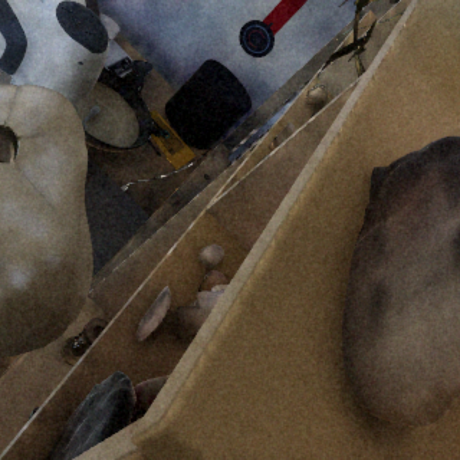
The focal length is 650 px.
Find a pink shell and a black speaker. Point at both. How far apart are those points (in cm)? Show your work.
Pink shell: at (157, 311), depth ~ 51.2 cm
Black speaker: at (209, 105), depth ~ 139.5 cm
Offset across the image ~ 33.8 cm
Depth offset = 139.5 - 51.2 = 88.3 cm
Total distance = sqrt(offset across the image**2 + depth offset**2) = sqrt(33.8**2 + 88.3**2) = 94.5 cm
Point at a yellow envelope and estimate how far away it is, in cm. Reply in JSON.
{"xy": [174, 144], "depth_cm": 143.6}
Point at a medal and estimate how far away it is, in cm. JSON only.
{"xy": [260, 39], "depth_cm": 149.4}
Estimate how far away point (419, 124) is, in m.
0.390
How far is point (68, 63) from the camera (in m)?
0.764
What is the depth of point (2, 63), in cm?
78.1
